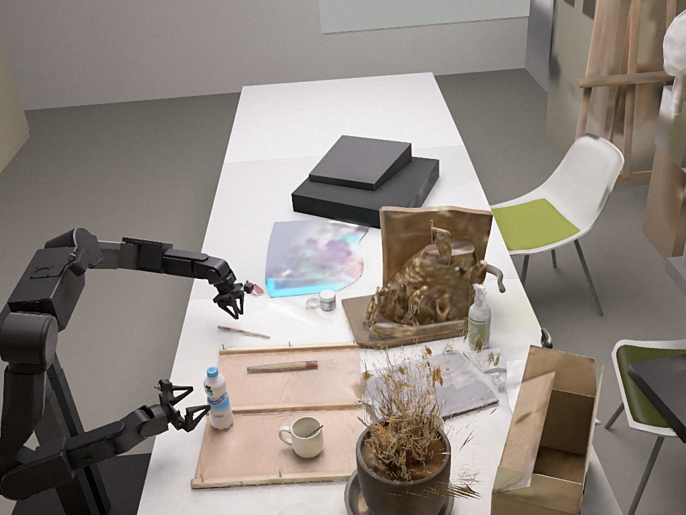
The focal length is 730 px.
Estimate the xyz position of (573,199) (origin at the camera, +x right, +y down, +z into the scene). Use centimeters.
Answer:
(113.8, -28.6, 362.2)

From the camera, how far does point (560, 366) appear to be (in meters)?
1.871

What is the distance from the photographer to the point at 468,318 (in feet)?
7.625

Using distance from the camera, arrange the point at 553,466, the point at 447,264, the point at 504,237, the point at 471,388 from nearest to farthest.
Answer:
the point at 553,466 → the point at 471,388 → the point at 447,264 → the point at 504,237

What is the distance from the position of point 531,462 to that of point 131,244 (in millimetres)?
1496

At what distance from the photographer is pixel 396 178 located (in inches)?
127.90

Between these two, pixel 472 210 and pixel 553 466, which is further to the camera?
pixel 472 210

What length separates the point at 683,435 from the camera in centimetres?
232.2

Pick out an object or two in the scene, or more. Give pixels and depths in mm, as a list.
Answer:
- white chair (574, 180): 3635 mm
- plant pot (408, 452): 1750 mm
- cardboard box (556, 476): 1890 mm
- large flat black box (315, 201): 3148 mm
- dark wedge-shaped block (354, 166): 3260 mm

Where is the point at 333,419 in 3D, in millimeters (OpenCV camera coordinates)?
(-26, 468, 2127)

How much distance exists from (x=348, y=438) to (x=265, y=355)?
0.468 meters

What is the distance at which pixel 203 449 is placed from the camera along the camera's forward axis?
2.060m

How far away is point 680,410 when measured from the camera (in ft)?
7.743

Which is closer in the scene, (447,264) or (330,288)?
(447,264)

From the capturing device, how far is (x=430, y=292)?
240.1cm

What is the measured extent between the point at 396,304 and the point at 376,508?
812mm

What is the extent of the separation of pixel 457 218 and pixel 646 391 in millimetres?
882

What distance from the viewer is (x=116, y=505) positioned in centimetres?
252.8
